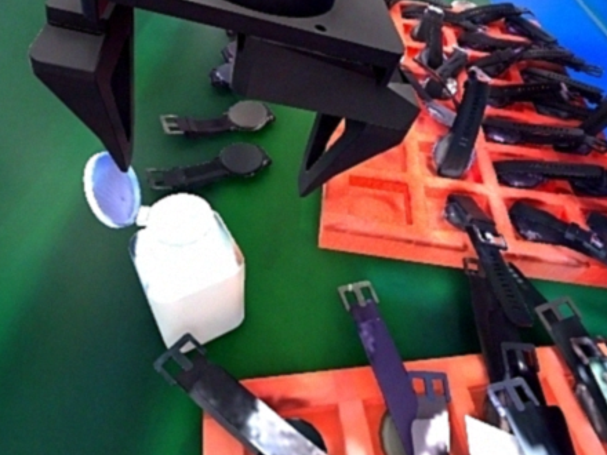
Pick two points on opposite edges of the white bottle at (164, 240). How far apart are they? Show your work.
True size: about 6.0 cm
Edge pixels: (132, 258), (216, 213)
Size in pixels = sqrt((216 - 132)^2 + (258 - 213)^2) = 95 px
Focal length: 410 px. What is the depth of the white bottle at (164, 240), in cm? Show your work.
Distance from the camera = focal length * true size / size in pixels = 410 * 6.0 / 95 = 25.9 cm
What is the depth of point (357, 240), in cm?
36.4
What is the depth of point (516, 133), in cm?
47.1
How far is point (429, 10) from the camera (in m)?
0.604
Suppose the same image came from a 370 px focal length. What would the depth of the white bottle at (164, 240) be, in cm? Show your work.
Distance from the camera = focal length * true size / size in pixels = 370 * 6.0 / 95 = 23.4 cm
